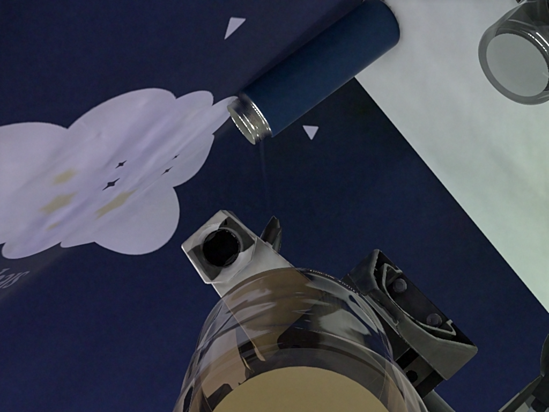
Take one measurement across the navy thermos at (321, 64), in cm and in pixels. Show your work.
Actual span ≈ 21.9 cm
Opposite edges: (238, 127), (392, 12)
Span in pixels = √((392 − 238)² + (127 − 12)²) = 192 px
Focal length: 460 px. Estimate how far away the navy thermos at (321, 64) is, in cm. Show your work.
Depth = focal length × actual span ÷ span in pixels = 460 × 21.9 ÷ 192 = 52.5 cm
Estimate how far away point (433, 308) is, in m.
0.206
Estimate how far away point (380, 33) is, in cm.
51.7
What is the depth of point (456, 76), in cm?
49.8
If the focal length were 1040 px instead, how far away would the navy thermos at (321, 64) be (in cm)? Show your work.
Depth = focal length × actual span ÷ span in pixels = 1040 × 21.9 ÷ 192 = 118.6 cm
